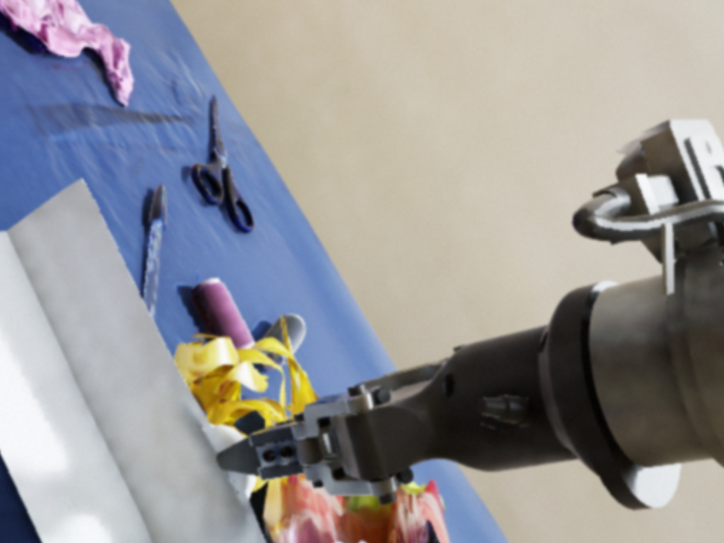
Q1. Give the depth of the yellow measuring tape at x=208, y=376 relative to the camera. Reply in plain English.
A1. I'd estimate 61.4 centimeters.

Q2. camera to the clear pen at x=156, y=233 distance pls
Reply in plain English.
A2. Around 67.4 centimeters.

Q3. How far is the point at x=180, y=317 from me, looking through this camera? Reply in plain English.
A3. That's 65.6 centimeters.

Q4. How far does the camera sit from the white paper at x=30, y=315? Reply in plain English.
A4. It's roughly 51.6 centimeters from the lens.

Q5. How far off is the point at x=358, y=394 from the yellow measuring tape at x=208, y=376? Reply in plain English.
A5. Roughly 24.1 centimeters.

Q6. Looking at this photo, what's the depth of the black handled scissors at x=228, y=190? Reply in plain English.
A6. 79.2 centimeters from the camera.

Q7. Which object lies further away from the lens, the point at x=358, y=394 or the point at x=664, y=6? Reply in plain English.
A7. The point at x=664, y=6.

Q8. Quick check: how far is the black handled scissors at x=228, y=190 from the white paper at x=30, y=315? Reply in plain English.
A8. approx 29.4 centimeters

